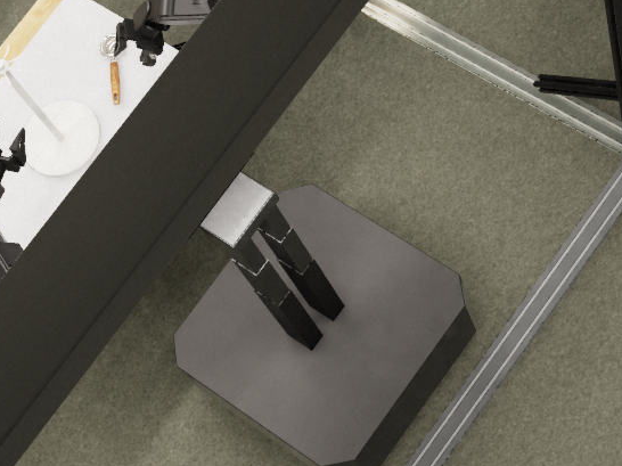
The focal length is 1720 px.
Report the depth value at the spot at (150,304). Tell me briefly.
484 cm, roughly.
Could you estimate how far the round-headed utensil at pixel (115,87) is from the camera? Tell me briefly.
440 cm or so.
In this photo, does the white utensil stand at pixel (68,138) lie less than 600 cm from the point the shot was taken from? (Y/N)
Y
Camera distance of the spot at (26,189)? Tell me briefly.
The spot at (26,189) sits about 437 cm away.
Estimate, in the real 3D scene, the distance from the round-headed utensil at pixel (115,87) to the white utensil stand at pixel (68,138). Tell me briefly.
18 cm
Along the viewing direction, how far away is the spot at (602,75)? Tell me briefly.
Approximately 478 cm.
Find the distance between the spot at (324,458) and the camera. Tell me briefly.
430 cm, roughly.
